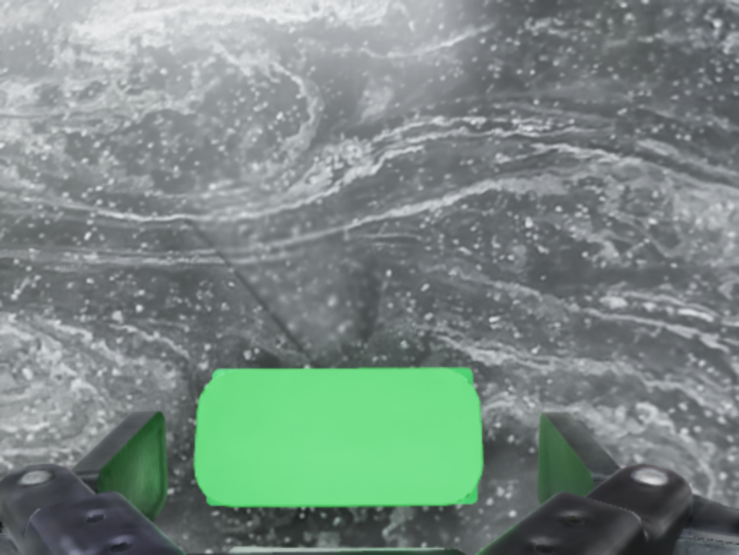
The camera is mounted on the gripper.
* **farther item, pixel (433,317) vs pixel (478,464):** Pixel (433,317)
* **depth to the green block at (401,415):** 14 cm
* **depth to pixel (720,474):** 17 cm
* **depth of pixel (29,357):** 18 cm
* **farther one between pixel (355,172) and pixel (217,399):** Pixel (355,172)
* **distance from camera to pixel (172,416):** 17 cm
